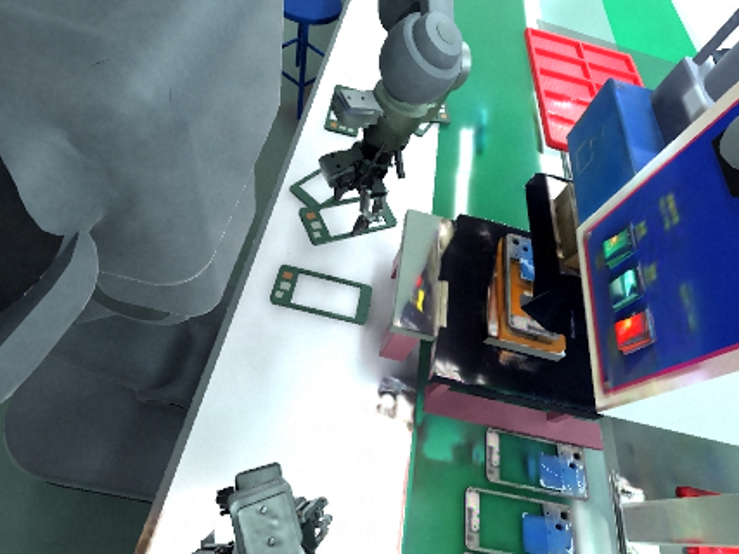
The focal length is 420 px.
Input: Which is closer to the camera if you compare the point at (637, 208) and the orange fixture at (540, 347)? Use a full sentence.
Output: Between the orange fixture at (540, 347) and the point at (637, 208), the nearer to the camera turns out to be the point at (637, 208).
Input: How far off is the point at (47, 270) from whoever took this picture (centimetres)? Use a full sentence.
Output: Measured from the camera, the point at (47, 270) is 22.3 centimetres away.
Input: Find the distance between the point at (623, 345) and the camera. Report lengths in centimetres. Answer in a sentence.
Output: The distance from the camera to the point at (623, 345) comes out to 29.5 centimetres.
